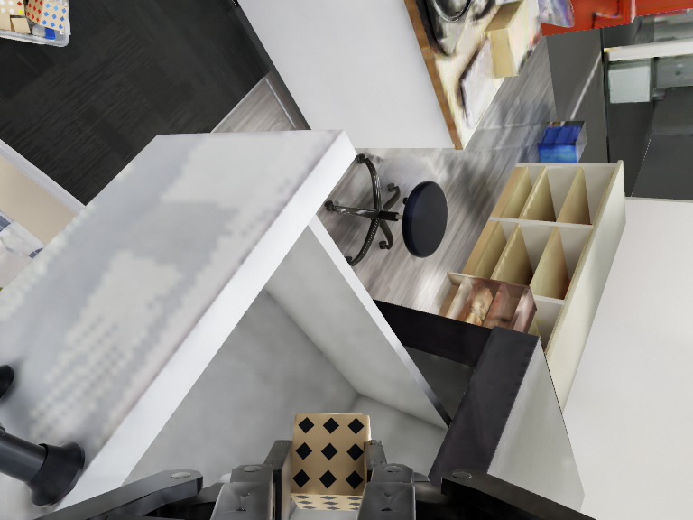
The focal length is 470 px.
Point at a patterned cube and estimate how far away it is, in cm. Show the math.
Location: (314, 478)
Edge pixels: (328, 509), (332, 413)
Apparent size = sqrt((332 - 328)**2 + (509 - 413)**2) = 96 px
Physical size ~ 3.7 cm
Depth = focal length * physical size / apparent size = 470 * 3.7 / 96 = 18.1 cm
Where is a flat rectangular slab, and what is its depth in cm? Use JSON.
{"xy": [476, 95], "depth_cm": 184.7}
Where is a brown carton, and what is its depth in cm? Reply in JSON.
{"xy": [510, 28], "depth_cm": 178.7}
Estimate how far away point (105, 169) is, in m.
1.662
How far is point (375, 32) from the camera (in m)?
1.676
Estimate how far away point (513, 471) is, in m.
0.358
